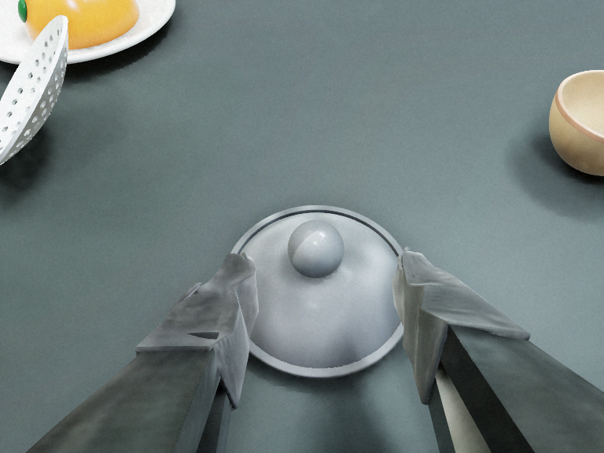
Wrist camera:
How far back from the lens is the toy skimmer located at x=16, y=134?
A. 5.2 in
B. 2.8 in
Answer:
A. 5.2 in
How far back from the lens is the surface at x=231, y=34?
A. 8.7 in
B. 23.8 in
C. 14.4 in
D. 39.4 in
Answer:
A. 8.7 in
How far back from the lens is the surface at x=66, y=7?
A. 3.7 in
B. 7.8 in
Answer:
B. 7.8 in
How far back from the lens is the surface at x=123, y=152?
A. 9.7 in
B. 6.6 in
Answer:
B. 6.6 in
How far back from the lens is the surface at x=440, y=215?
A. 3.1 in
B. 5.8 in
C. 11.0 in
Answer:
B. 5.8 in
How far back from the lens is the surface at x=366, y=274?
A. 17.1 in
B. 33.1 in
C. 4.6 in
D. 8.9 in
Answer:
C. 4.6 in
